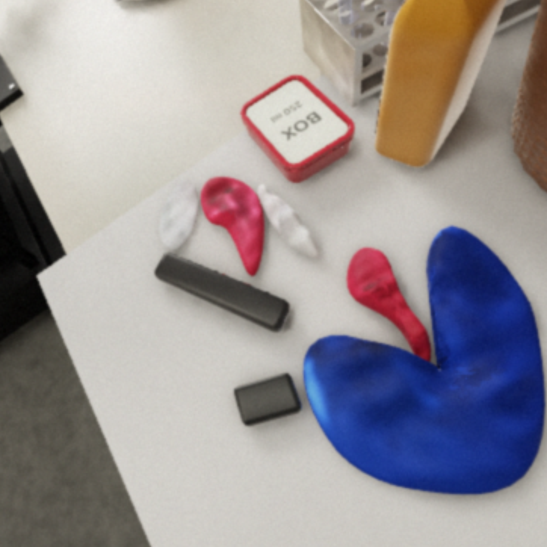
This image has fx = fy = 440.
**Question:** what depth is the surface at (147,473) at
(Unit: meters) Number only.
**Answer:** 0.402

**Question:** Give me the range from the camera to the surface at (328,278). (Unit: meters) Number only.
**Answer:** 0.449

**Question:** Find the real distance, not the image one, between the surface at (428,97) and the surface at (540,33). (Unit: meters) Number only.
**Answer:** 0.079

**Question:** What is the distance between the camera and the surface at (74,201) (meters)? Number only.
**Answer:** 0.522

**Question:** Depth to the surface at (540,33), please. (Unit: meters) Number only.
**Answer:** 0.361

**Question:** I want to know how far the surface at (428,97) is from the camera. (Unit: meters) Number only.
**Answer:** 0.382

